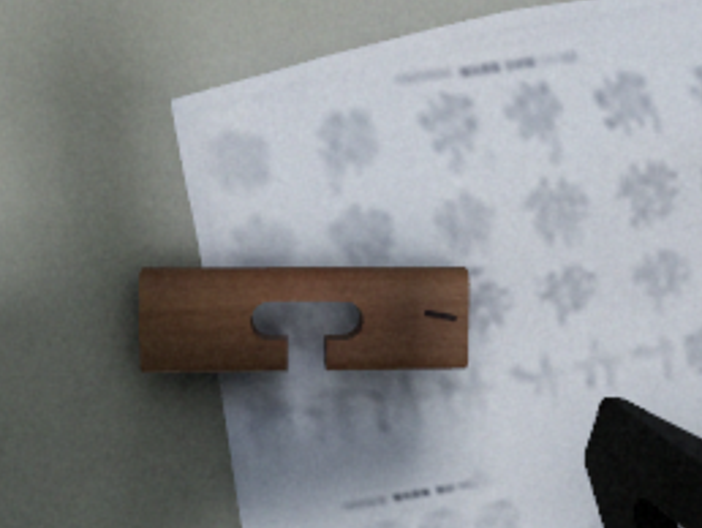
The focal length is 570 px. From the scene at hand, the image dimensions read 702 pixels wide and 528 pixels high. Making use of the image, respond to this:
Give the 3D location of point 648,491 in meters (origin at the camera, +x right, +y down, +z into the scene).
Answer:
(0.040, 0.030, 0.078)

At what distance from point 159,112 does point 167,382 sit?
76 mm

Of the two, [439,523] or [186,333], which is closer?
[186,333]

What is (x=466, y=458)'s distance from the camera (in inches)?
6.74

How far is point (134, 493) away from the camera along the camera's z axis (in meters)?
0.161

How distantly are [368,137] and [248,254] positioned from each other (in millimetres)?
48

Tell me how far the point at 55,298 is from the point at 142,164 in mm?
45

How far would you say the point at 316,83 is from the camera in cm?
16.2

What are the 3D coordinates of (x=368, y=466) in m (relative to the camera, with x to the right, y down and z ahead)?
(0.005, 0.060, 0.168)

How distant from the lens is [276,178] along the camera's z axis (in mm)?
162

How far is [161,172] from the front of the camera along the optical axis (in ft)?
0.522

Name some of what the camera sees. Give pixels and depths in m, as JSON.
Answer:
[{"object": "wooden burr stick", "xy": [191, 333], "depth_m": 0.150}]

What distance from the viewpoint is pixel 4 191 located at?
0.154 meters

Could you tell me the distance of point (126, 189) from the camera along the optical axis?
15.8 cm

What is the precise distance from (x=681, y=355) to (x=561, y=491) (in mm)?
55

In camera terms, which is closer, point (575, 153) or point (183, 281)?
point (183, 281)

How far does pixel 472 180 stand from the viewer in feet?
0.554
